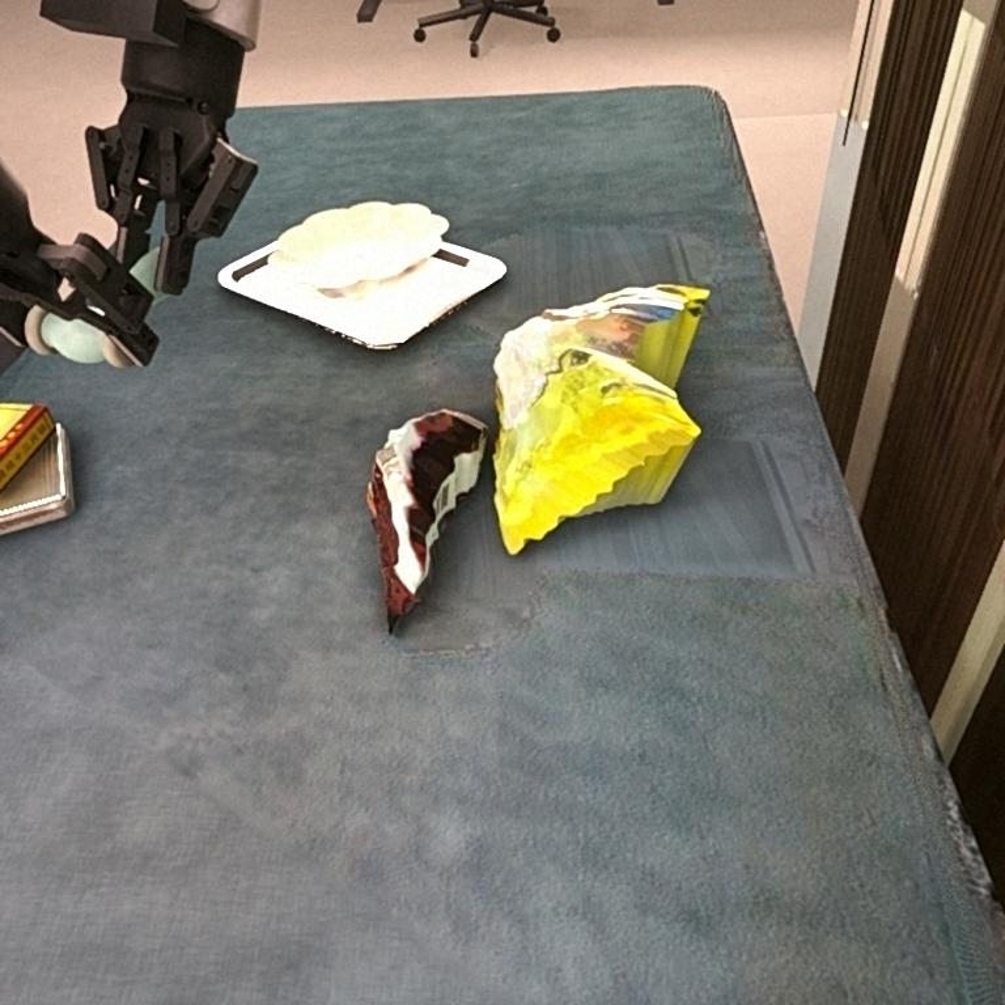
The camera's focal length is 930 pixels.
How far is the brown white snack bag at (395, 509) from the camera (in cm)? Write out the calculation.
Physical size ~ 5.9 cm
Opposite edges: (367, 497), (442, 531)
Size in the image = sqrt((442 - 367)**2 + (531 - 497)**2) = 82 px
Depth = focal length * physical size / size in the image = 930 * 5.9 / 82 = 66.9 cm
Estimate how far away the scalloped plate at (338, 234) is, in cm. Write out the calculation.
Physical size ~ 18.1 cm
Opposite edges: (269, 263), (447, 226)
Size in the image = sqrt((447 - 269)**2 + (263 - 226)**2) = 182 px
Depth = focal length * physical size / size in the image = 930 * 18.1 / 182 = 92.5 cm
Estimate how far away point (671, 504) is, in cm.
65.4
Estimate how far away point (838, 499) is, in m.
0.648
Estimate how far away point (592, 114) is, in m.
1.237
